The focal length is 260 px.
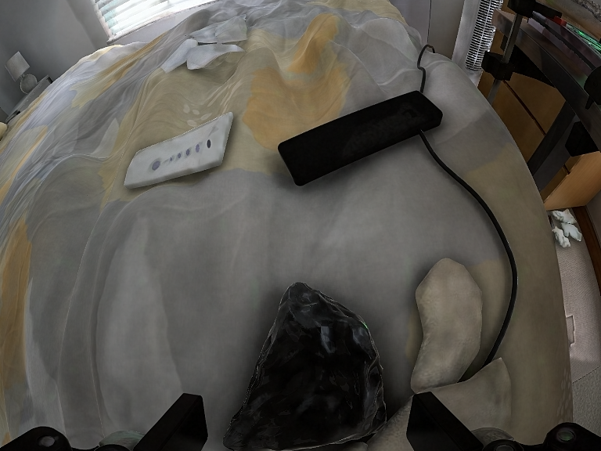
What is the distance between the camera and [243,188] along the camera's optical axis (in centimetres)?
21.1

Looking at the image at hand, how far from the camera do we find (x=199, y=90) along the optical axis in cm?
35.9

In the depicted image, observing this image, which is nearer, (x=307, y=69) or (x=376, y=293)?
(x=376, y=293)

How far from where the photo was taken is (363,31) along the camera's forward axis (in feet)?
1.074

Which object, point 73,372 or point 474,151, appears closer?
point 73,372

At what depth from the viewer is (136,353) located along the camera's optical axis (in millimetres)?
124

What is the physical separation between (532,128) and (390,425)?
1.290m

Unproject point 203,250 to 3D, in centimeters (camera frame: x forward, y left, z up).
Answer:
(17.7, 6.9, -1.8)

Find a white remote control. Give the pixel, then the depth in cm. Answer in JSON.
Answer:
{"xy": [149, 170], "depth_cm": 23.3}

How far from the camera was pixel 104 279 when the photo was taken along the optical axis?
0.462 ft

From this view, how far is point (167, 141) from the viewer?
250 millimetres

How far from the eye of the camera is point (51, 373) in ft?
0.443

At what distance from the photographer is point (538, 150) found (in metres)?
0.474

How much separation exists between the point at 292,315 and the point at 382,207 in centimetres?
10.6

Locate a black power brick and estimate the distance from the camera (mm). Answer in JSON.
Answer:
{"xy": [376, 121], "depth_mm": 223}

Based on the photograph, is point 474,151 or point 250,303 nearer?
point 250,303

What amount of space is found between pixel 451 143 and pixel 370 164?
0.086 m

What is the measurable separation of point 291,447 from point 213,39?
0.627m

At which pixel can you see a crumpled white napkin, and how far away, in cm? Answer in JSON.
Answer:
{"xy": [228, 30], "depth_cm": 41.1}

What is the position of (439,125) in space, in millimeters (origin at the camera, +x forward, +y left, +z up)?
(234, -143, 103)
